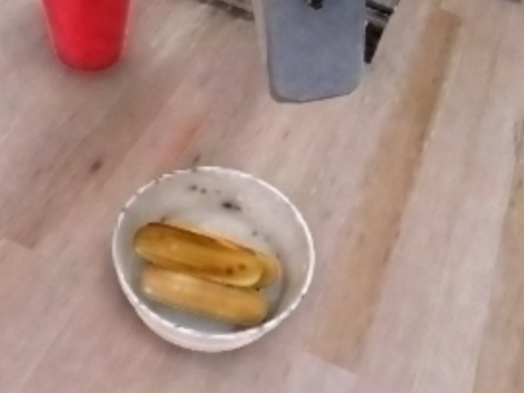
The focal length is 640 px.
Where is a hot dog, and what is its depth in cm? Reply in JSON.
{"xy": [192, 295], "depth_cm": 35.9}
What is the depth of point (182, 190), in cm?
39.1
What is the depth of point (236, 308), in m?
0.359
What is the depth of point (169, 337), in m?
0.345
